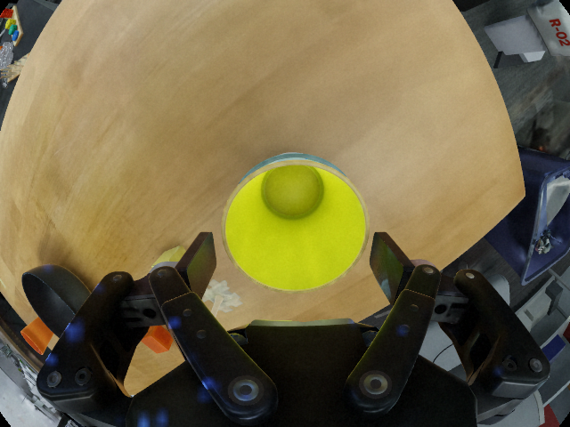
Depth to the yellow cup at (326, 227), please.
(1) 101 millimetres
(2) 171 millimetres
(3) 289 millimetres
2

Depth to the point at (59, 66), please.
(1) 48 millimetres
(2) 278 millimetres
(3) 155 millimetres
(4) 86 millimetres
3

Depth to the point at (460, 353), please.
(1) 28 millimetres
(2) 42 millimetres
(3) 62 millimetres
3

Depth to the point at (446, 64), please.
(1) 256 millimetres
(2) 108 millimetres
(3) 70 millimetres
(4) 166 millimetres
4

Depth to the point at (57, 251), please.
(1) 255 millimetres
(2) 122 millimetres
1

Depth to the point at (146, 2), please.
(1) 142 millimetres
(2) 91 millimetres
1

